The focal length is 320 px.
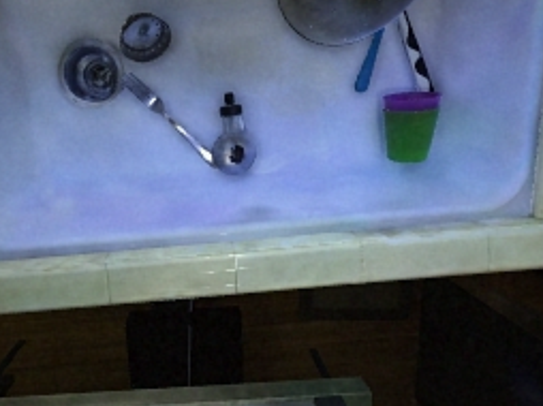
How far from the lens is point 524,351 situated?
1257 millimetres

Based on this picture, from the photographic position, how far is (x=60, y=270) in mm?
341

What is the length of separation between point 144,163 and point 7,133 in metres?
0.21

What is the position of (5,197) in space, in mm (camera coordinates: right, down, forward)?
(-394, -9, 378)

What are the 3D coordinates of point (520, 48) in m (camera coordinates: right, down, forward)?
(0.282, -0.198, 0.450)

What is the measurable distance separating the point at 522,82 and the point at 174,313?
2.285 feet

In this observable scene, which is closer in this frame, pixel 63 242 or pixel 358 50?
pixel 63 242

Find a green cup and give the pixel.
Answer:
[407,142]

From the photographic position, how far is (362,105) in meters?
0.56

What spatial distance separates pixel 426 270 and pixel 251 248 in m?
0.21

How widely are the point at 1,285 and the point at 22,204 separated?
0.439 feet

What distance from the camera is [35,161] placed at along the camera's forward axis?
0.44 m

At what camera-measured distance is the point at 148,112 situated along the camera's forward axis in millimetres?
480

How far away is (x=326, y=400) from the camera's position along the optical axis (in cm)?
47.3

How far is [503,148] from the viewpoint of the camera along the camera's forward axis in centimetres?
49.5

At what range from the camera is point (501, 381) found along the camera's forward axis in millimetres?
1361
